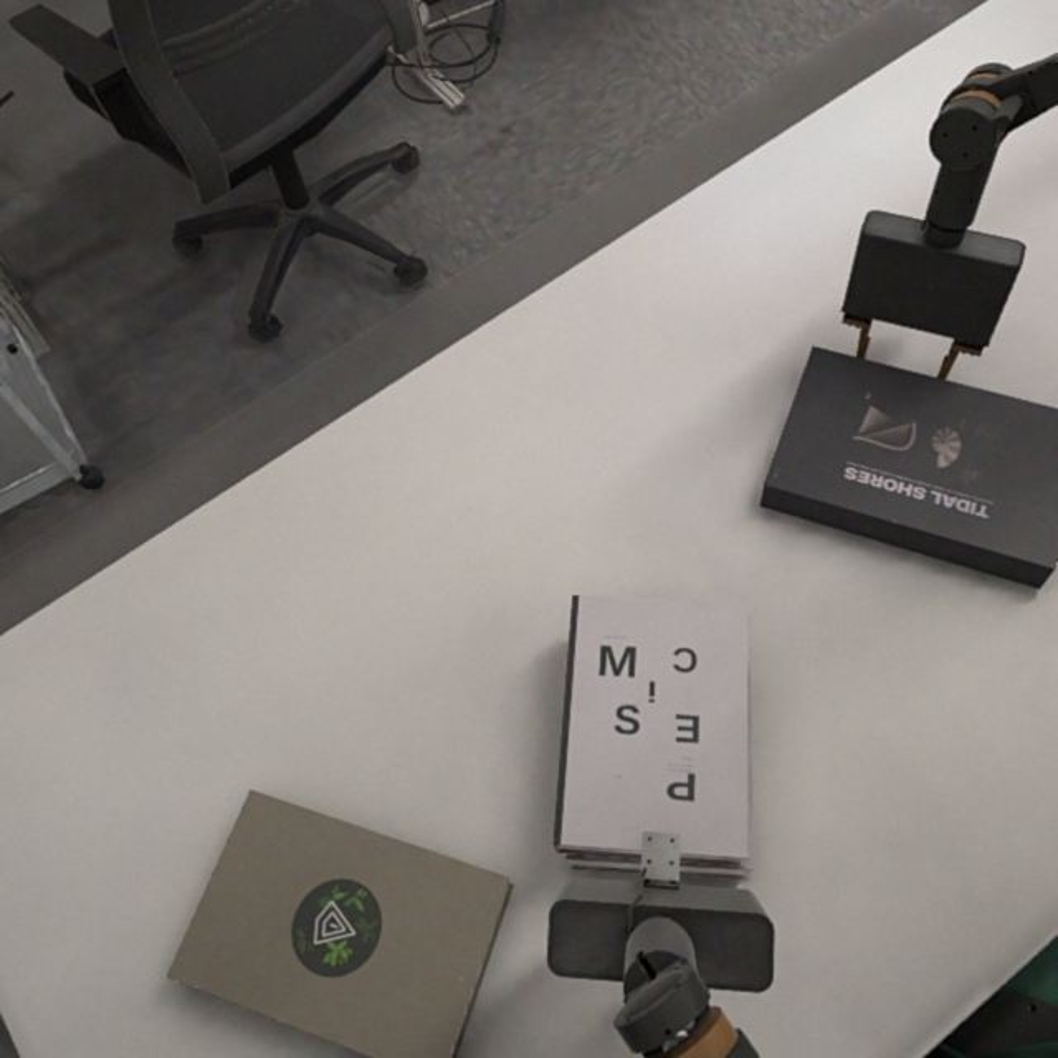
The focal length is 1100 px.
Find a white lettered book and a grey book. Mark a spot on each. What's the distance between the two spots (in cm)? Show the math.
White lettered book: at (640, 671), depth: about 92.9 cm
Grey book: at (392, 961), depth: about 88.2 cm
Offset across the image: about 30.4 cm
Depth offset = 92.9 - 88.2 = 4.7 cm
Straight-line distance = sqrt(offset across the image^2 + depth offset^2) = sqrt(30.4^2 + 4.7^2) = 30.8 cm
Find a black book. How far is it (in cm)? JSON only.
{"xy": [931, 458], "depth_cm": 103.7}
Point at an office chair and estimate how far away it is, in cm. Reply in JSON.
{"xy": [248, 95], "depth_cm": 165.9}
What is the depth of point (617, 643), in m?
0.94
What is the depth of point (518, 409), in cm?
116.0
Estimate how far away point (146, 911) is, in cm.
95.4
